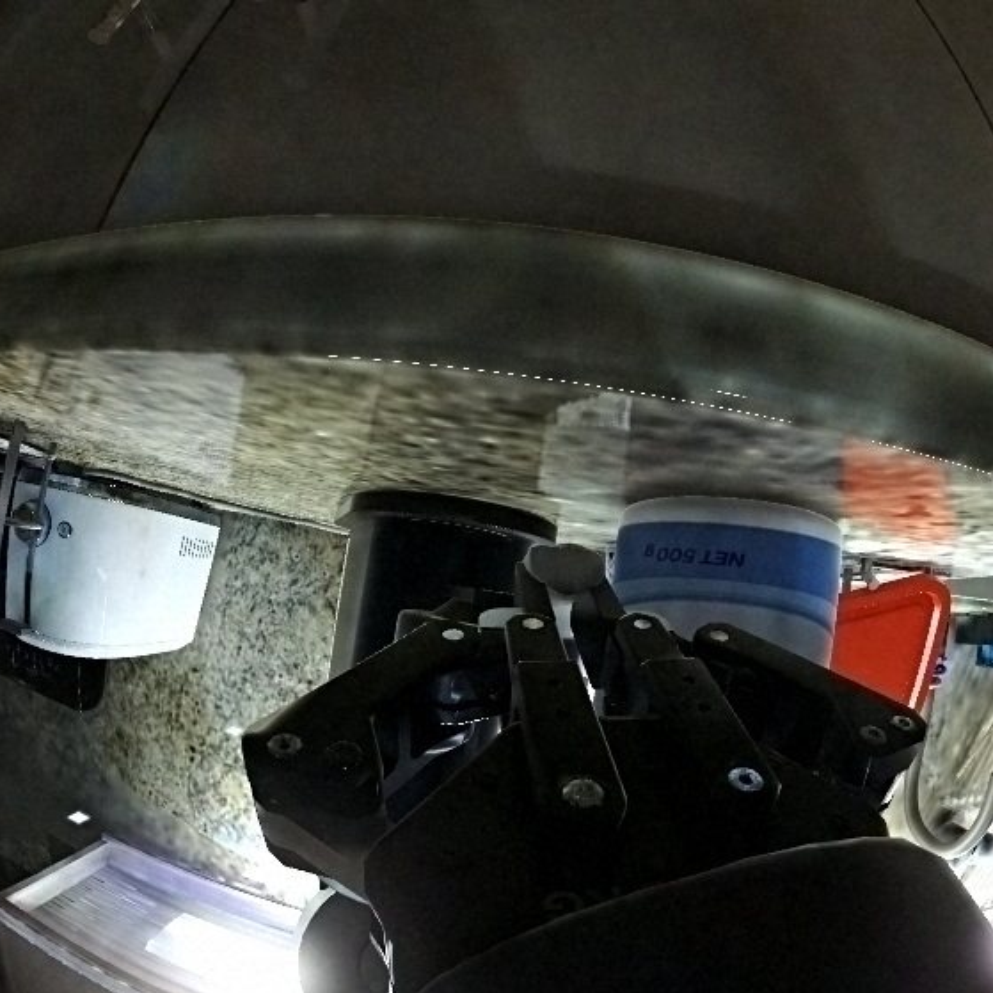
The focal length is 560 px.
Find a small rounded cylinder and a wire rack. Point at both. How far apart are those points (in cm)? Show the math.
Small rounded cylinder: pixel (565, 578), depth ≈ 14.8 cm
Wire rack: pixel (13, 452), depth ≈ 26.3 cm
Difference across the image ≈ 29.9 cm
Depth difference = 26.3 − 14.8 = 11.5 cm
Distance = √(difference across the image² + depth difference²) = √(29.9² + 11.5²) = 32.0 cm
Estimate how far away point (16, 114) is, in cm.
19.3
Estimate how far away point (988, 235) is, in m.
0.136
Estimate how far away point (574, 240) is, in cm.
12.0
